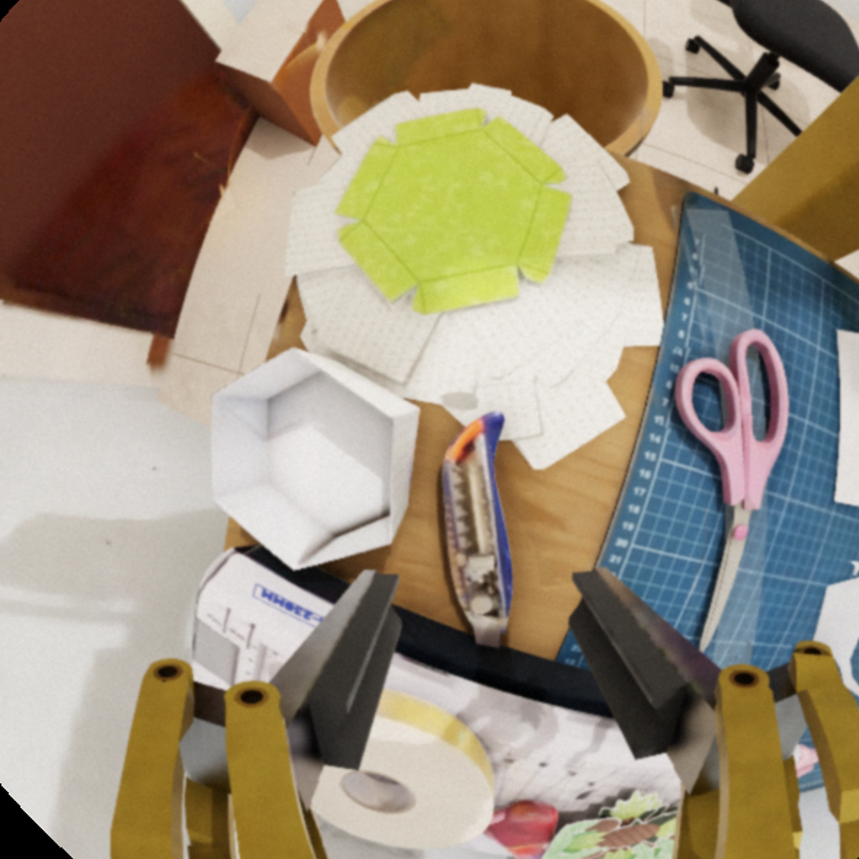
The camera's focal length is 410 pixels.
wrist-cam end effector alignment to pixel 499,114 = 14 mm right, 247 mm up
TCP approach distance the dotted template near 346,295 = 88 mm
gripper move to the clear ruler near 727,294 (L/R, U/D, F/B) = 147 mm right, 131 mm up, 71 mm forward
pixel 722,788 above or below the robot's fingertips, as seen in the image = Below
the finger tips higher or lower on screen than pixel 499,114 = Lower
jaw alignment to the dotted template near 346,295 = 73 mm left, 128 mm up
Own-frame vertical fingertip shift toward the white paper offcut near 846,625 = Down
